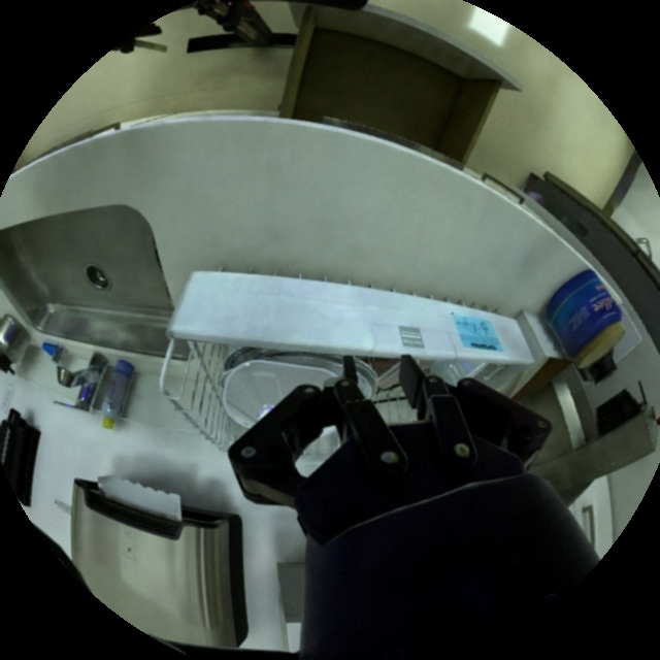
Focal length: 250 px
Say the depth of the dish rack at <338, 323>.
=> 273 mm.
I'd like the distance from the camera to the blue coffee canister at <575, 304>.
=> 311 mm.
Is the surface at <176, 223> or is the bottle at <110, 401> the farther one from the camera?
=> The bottle at <110, 401>.
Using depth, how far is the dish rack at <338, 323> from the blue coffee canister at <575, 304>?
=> 485 mm.
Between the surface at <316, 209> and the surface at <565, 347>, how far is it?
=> 562 mm.
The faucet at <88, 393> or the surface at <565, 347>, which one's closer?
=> The surface at <565, 347>.
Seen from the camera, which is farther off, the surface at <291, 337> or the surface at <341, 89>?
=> The surface at <341, 89>.
